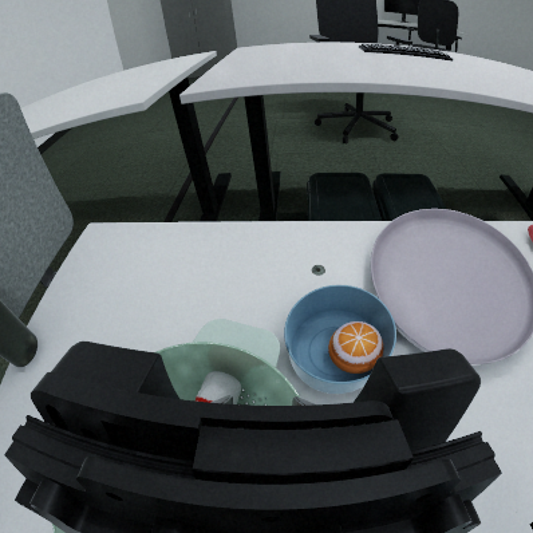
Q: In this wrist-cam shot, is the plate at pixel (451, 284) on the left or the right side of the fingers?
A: I'd say right.
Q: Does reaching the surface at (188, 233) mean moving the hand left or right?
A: From what I can see, left.
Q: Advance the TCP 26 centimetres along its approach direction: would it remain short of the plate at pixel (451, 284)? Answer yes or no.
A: no
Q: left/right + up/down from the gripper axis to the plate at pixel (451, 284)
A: Move 25.7 centimetres to the right and 4.4 centimetres down.
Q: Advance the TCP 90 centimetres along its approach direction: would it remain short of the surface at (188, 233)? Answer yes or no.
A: no
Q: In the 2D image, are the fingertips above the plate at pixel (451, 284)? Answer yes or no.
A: No.
